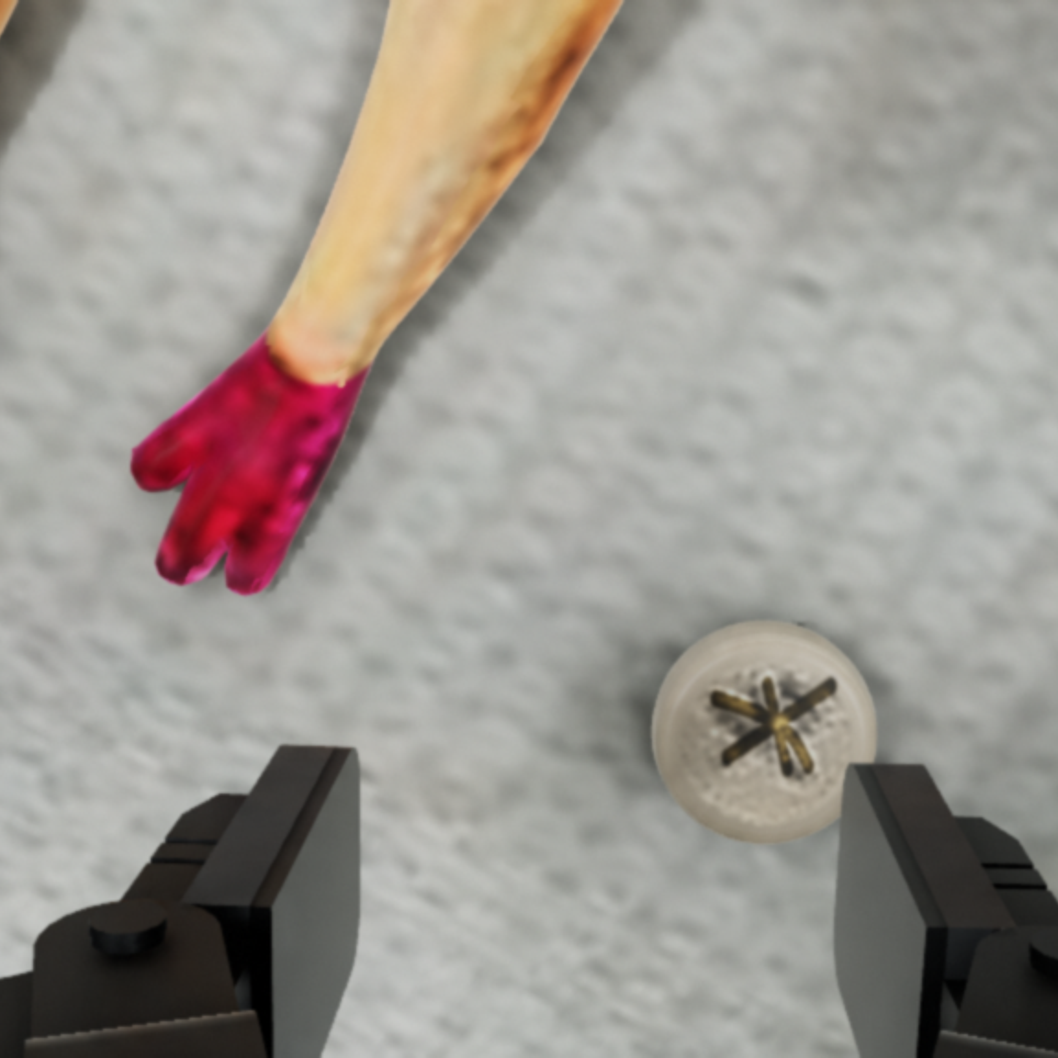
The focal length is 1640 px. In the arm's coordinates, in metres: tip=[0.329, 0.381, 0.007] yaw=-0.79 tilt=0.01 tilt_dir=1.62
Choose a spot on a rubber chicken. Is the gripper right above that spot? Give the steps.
Rubber chicken: at (423, 158)
Going straight down, the gripper lands at: (604, 708)
Gap right in the image ≈ -0.021 m
Gap up in the image ≈ 0.064 m
Image right, in the arm's axes = (cos(yaw), sin(yaw)) = (cos(-0.79), sin(-0.79)) = (0.704, -0.710)
Image up, in the arm's axes = (-sin(yaw), cos(yaw)) = (0.710, 0.704)
Move = gap right × image right + gap up × image up = -0.021 × (0.704, -0.710) + 0.064 × (0.710, 0.704) = (0.031, 0.060) m
Goal = tip + move = (0.329, 0.381) + (0.031, 0.060) = (0.360, 0.441) m
Length of the move = √(0.031² + 0.060²) = 0.068 m
Lined up (within 0.02 m)? 0.068 ≥ 0.02, so no
